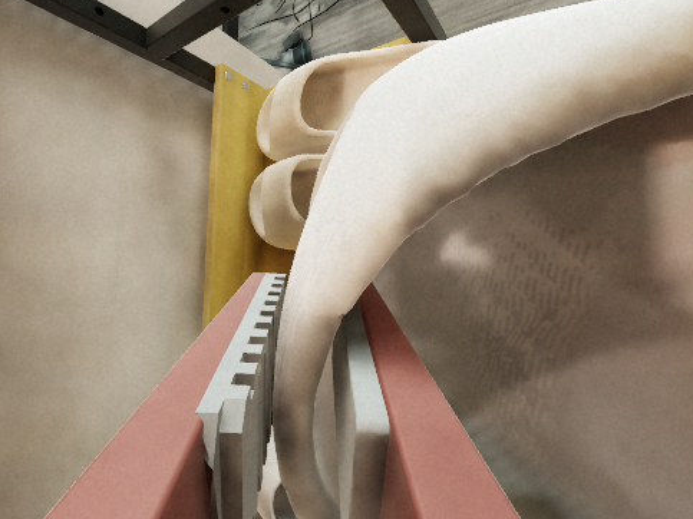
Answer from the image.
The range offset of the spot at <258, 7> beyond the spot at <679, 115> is 117.9 cm.
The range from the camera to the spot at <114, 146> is 38.2 cm.
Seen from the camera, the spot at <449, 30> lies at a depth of 86.7 cm.
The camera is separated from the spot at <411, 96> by 5.1 cm.
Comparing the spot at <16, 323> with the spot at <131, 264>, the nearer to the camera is the spot at <16, 323>.
